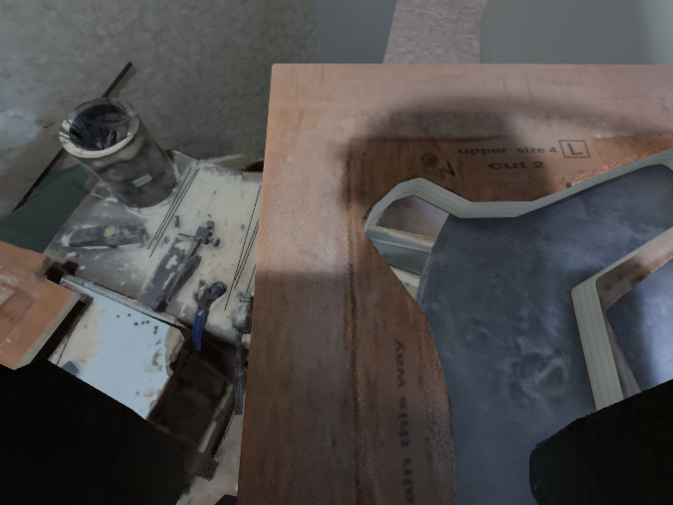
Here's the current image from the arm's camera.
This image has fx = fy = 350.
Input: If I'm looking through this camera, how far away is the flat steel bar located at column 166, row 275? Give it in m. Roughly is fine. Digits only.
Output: 0.56
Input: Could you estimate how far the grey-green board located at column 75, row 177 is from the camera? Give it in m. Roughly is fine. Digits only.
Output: 0.89
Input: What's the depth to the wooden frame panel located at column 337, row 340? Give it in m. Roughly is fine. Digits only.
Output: 0.10
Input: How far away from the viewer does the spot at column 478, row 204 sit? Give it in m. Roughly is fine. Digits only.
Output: 0.12
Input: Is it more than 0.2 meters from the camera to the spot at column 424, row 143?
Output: no
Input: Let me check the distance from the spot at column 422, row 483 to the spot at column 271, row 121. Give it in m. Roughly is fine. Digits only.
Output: 0.13
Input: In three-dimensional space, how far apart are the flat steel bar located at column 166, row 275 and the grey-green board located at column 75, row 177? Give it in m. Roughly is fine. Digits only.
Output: 0.56
